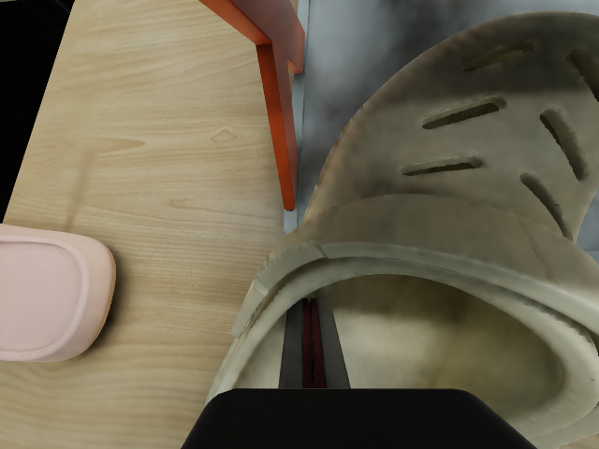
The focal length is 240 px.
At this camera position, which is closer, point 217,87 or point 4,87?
point 217,87

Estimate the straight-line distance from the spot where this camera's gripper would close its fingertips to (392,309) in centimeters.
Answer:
4.5

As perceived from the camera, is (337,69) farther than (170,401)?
Yes

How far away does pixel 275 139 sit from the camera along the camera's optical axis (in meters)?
0.13

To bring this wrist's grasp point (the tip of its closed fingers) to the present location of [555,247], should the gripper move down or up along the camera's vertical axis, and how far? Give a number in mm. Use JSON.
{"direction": "up", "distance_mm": 32}

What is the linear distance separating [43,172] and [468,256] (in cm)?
32.5

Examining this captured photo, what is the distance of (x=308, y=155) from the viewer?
17.1 centimetres

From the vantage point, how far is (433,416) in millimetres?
17

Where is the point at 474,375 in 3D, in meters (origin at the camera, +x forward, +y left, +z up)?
(0.078, -0.057, -0.049)

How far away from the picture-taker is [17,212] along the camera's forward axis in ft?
0.71

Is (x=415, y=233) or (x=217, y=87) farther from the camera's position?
(x=217, y=87)

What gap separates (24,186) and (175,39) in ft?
0.64

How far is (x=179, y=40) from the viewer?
229mm

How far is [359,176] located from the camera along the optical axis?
3.41 inches

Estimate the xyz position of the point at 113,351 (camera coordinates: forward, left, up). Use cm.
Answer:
(17.5, 13.5, -9.2)

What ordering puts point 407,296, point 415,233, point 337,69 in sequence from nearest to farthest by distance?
point 415,233, point 407,296, point 337,69

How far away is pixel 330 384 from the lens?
6.0cm

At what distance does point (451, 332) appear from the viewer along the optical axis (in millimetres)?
101

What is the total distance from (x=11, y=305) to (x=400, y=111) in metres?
0.27

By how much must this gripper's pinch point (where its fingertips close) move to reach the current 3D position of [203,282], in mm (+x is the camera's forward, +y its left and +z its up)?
(77, 74, -6)

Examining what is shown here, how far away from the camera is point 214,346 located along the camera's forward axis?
16.4 centimetres

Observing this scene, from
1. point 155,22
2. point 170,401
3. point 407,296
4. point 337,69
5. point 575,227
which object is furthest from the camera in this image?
point 155,22

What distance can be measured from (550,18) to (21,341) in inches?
12.66

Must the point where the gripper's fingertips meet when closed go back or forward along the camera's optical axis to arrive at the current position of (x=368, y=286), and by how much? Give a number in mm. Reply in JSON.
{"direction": "forward", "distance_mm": 23}

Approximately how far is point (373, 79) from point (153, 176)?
0.19m

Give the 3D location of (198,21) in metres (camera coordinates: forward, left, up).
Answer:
(0.230, 0.097, 0.194)

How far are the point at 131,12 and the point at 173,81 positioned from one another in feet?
0.36
